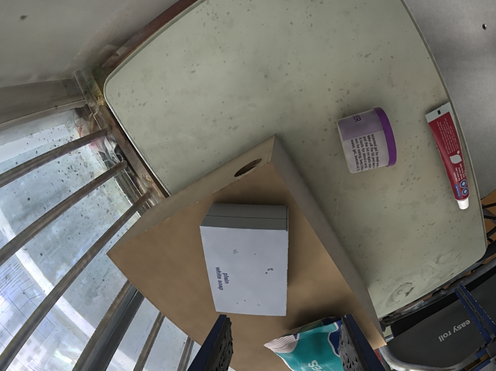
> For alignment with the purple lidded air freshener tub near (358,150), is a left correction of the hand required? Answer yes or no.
no
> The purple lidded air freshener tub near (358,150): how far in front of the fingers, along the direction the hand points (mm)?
104 mm
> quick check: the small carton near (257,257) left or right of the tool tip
left
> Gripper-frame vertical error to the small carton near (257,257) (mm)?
up by 34 mm
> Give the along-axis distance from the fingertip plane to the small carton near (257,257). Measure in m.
0.045 m
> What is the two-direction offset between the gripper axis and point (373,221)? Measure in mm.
right by 113 mm, up by 29 mm
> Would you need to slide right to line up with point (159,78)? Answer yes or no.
no
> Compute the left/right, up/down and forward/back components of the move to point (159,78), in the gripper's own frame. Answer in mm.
left by 143 mm, up by 196 mm, forward by 133 mm
